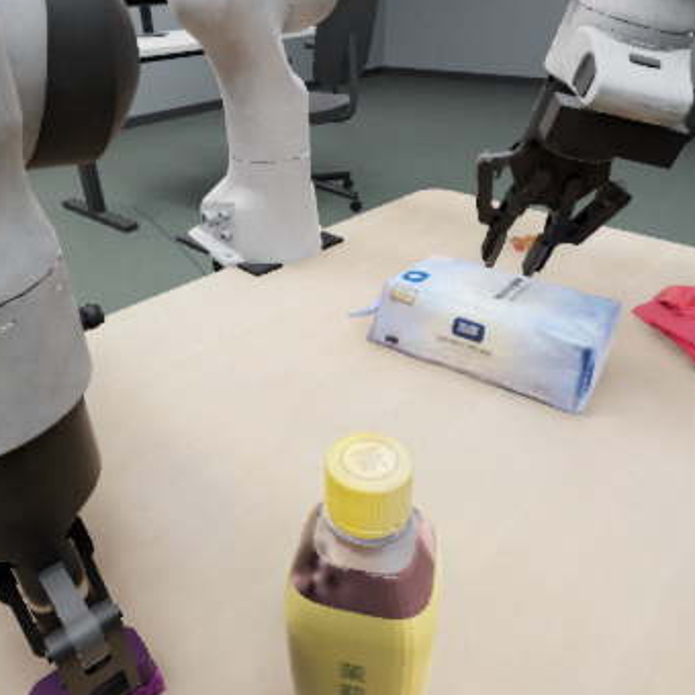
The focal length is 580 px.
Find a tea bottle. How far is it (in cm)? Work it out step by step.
Position in the image: (377, 642)
Edge pixels: (284, 615), (437, 615)
Size in the image = 437 - 284 = 153 px
Actual size ≈ 5.5 cm
Depth = focal length · actual size / size in the image = 580 · 5.5 / 153 = 20.8 cm
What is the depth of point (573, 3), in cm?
41.0
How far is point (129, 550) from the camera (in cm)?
41.6
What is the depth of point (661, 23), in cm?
37.4
